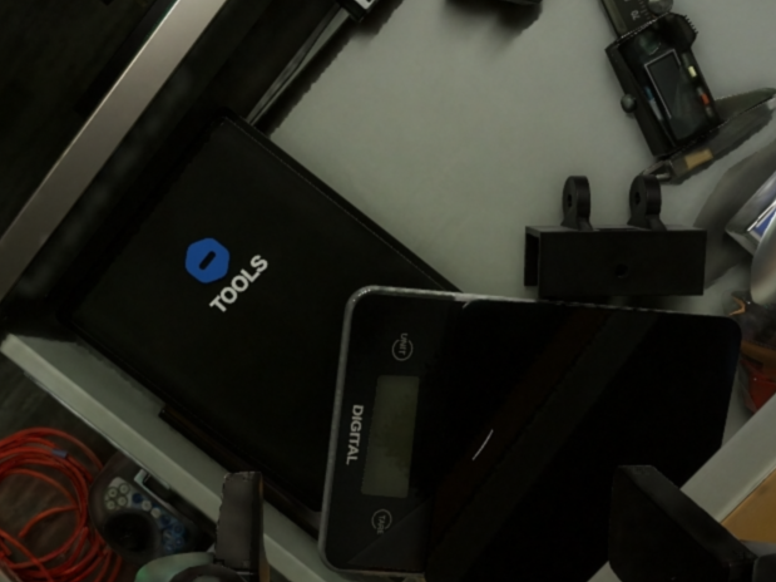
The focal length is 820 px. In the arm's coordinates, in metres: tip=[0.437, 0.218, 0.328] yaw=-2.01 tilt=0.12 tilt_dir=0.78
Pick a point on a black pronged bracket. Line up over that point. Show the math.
Black pronged bracket: at (656, 247)
Going straight down, the gripper lands at: (383, 299)
Offset right in the picture ≈ 0.127 m
Offset up in the picture ≈ 0.023 m
Picture right, in the arm's axes = (cos(yaw), sin(yaw)) = (cos(-2.01), sin(-2.01)) = (-0.425, -0.905)
Picture up, in the arm's axes = (-sin(yaw), cos(yaw)) = (0.905, -0.425)
Move = offset right × picture right + offset up × picture up = 0.127 × (-0.425, -0.905) + 0.023 × (0.905, -0.425) = (-0.033, -0.125) m
Goal = tip + move = (0.437, 0.218) + (-0.033, -0.125) = (0.404, 0.093) m
Length of the move = √((-0.033)² + (-0.125)²) = 0.129 m
Lined up to begin with (within 0.02 m)? 0.129 ≥ 0.02, so no
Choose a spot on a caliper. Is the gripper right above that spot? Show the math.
Caliper: at (675, 75)
Going straight down, the gripper lands at: (383, 299)
Offset right in the picture ≈ 0.139 m
Offset up in the picture ≈ 0.103 m
Picture right, in the arm's axes = (cos(yaw), sin(yaw)) = (cos(-2.01), sin(-2.01)) = (-0.425, -0.905)
Picture up, in the arm's axes = (-sin(yaw), cos(yaw)) = (0.905, -0.425)
Move = offset right × picture right + offset up × picture up = 0.139 × (-0.425, -0.905) + 0.103 × (0.905, -0.425) = (0.034, -0.170) m
Goal = tip + move = (0.437, 0.218) + (0.034, -0.170) = (0.471, 0.048) m
Length of the move = √(0.034² + (-0.170)²) = 0.173 m
Lined up (within 0.02 m)? 0.173 ≥ 0.02, so no
